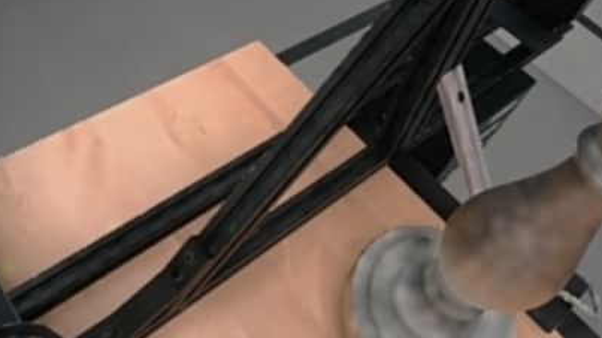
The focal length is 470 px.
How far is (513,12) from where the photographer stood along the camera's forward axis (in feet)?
1.722

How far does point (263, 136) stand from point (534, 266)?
266 mm

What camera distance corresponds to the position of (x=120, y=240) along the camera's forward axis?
0.334m

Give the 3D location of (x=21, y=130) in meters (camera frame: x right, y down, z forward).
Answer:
(-0.816, -0.111, 1.362)

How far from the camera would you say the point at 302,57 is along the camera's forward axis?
1.678 metres

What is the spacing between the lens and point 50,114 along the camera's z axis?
4.612ft

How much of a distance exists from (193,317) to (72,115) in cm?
127.7

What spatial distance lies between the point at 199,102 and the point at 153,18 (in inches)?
55.44

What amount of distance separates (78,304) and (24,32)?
1.562 metres

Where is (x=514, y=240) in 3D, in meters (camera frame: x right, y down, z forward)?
(0.092, 0.031, 0.201)

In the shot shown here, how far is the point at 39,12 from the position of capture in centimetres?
162.1

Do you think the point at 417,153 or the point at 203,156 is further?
the point at 417,153

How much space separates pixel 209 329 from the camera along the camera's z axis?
0.324 m

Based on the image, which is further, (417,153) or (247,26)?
(247,26)

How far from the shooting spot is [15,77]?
4.797 ft

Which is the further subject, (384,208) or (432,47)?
(384,208)

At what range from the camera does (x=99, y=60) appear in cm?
154.3
